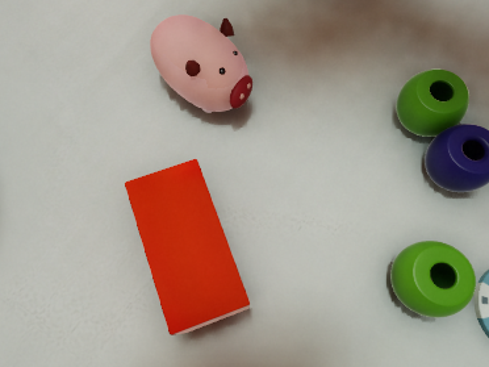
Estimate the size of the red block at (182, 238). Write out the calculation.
True size ≈ 6.0 cm
Edge pixels: (160, 170), (211, 323)
Size in the image = sqrt((211 - 160)^2 + (323 - 170)^2) = 161 px
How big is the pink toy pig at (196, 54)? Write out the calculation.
True size ≈ 4.5 cm
Edge pixels: (181, 14), (218, 111)
Size in the image = sqrt((218 - 181)^2 + (111 - 14)^2) = 104 px
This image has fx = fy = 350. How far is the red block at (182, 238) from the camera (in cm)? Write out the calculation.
Depth = focal length * true size / size in the image = 350 * 6.0 / 161 = 13.0 cm
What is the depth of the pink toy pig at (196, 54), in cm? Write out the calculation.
Depth = focal length * true size / size in the image = 350 * 4.5 / 104 = 15.1 cm
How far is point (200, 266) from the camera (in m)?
0.125
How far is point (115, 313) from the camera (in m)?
0.149
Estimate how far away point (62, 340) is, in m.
0.146
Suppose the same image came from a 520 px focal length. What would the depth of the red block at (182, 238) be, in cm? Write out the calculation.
Depth = focal length * true size / size in the image = 520 * 6.0 / 161 = 19.4 cm
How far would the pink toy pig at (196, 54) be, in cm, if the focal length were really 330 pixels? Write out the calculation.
Depth = focal length * true size / size in the image = 330 * 4.5 / 104 = 14.3 cm
